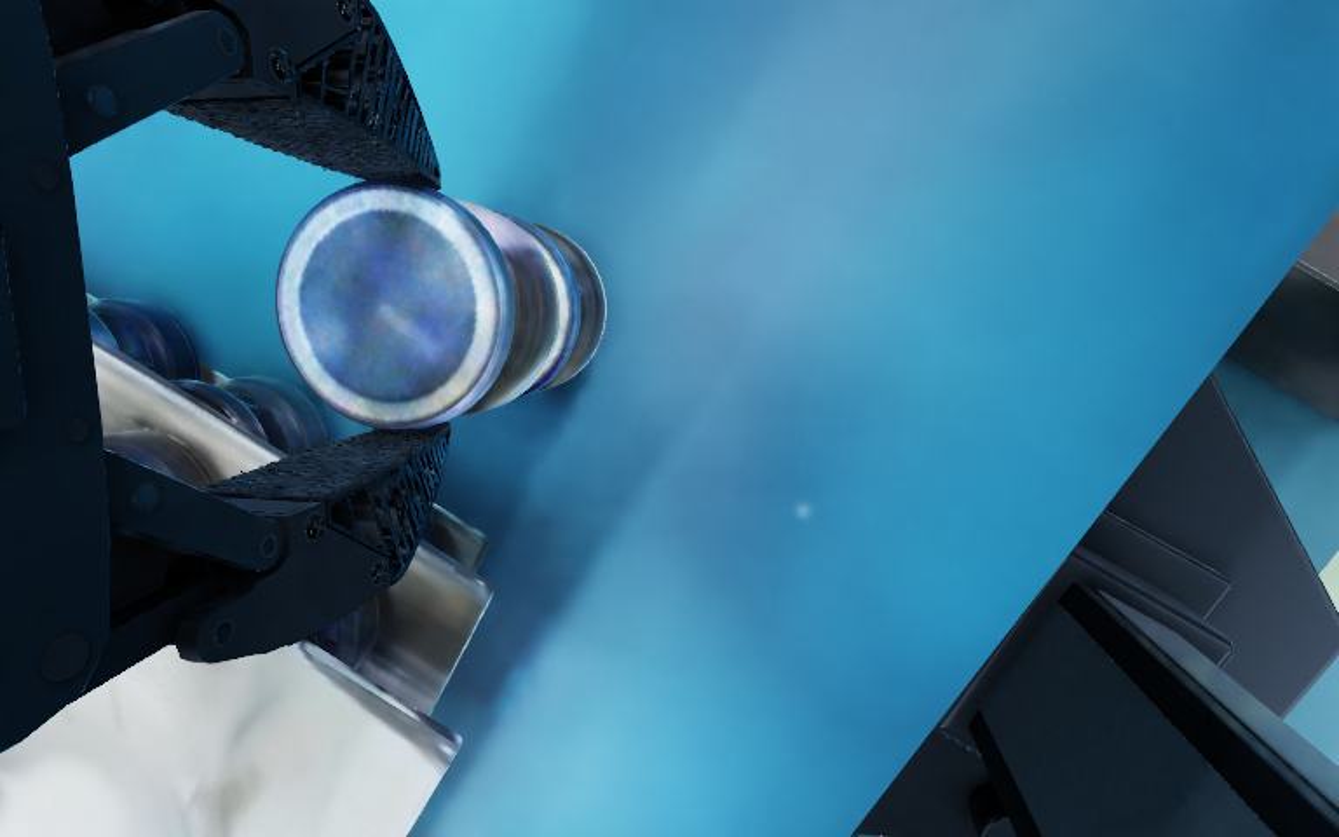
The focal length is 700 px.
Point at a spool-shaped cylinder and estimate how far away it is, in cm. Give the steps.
Pixel: (380, 330)
Edge pixels: (371, 426), (456, 198)
Span in the image = √((456 − 371)² + (426 − 198)²) = 243 px
Physical span ≈ 6.0 cm
Distance = focal length × physical span ÷ span in the image = 700 × 6.0 ÷ 243 = 17.3 cm
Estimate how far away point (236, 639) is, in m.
0.107
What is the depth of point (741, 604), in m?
0.268
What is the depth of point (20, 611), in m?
0.063
